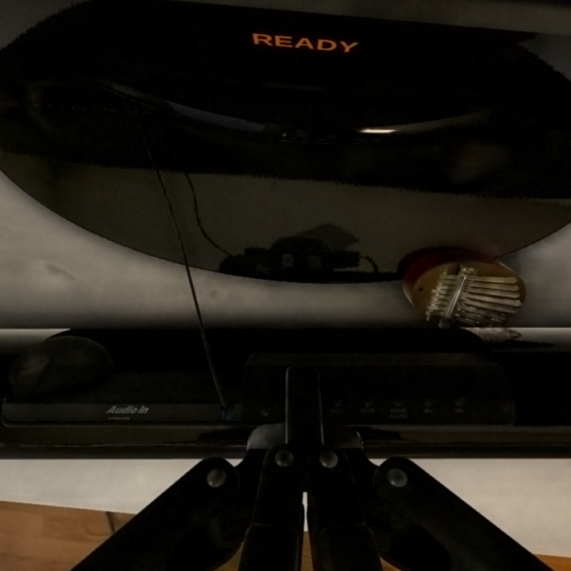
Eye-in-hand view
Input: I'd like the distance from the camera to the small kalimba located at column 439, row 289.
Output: ~207 mm.
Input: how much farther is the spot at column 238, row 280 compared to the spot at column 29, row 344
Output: ~51 mm.
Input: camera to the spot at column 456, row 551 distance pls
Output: ~89 mm.
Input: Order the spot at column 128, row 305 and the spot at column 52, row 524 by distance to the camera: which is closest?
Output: The spot at column 128, row 305.
